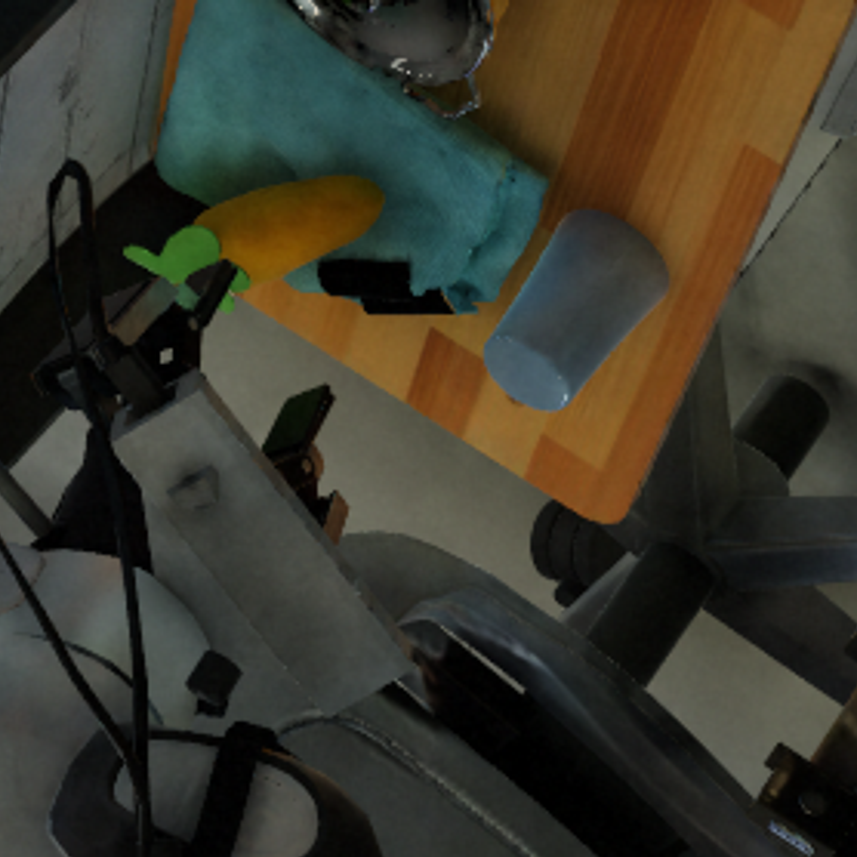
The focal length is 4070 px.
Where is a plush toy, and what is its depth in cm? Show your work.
Position in the image: (300, 229)
Edge pixels: (240, 195), (278, 276)
Size in pixels = sqrt((278 - 240)**2 + (276 - 195)**2) = 89 px
Physical size ~ 3.6 cm
Distance = focal length * physical size / size in pixels = 4070 * 3.6 / 89 = 164.6 cm
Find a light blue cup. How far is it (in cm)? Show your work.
Position in the image: (565, 349)
Edge pixels: (499, 385), (638, 231)
Size in pixels = sqrt((638 - 499)**2 + (385 - 231)**2) = 207 px
Physical size ~ 7.8 cm
Distance = focal length * physical size / size in pixels = 4070 * 7.8 / 207 = 153.4 cm
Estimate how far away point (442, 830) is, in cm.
211.6
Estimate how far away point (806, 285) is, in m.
2.519
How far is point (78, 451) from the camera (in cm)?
324.2
